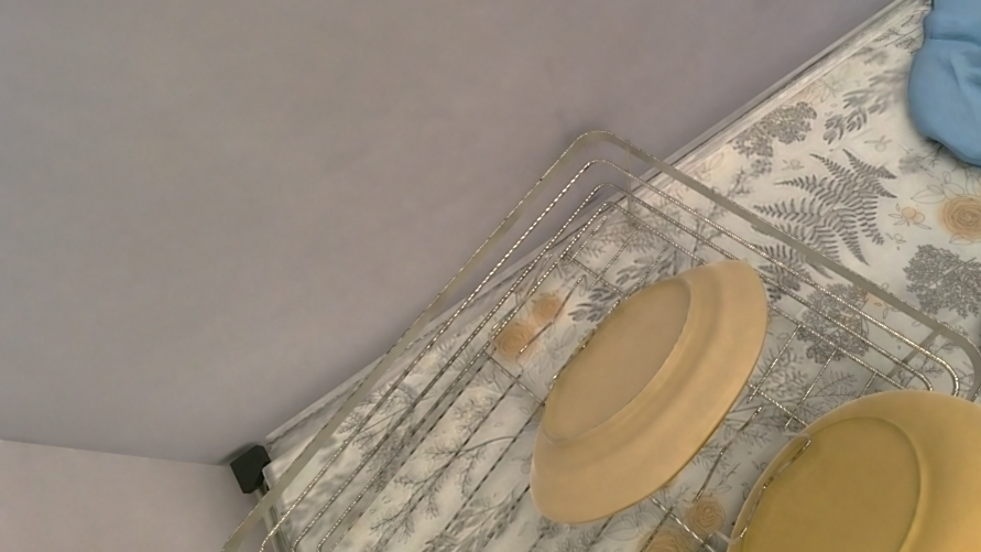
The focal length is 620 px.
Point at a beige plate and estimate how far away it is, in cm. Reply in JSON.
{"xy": [702, 345], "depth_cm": 34.0}
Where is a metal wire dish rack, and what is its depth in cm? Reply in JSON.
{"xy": [337, 419], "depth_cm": 42.3}
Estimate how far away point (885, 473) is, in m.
0.320
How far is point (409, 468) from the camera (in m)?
0.510
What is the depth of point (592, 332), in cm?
44.4
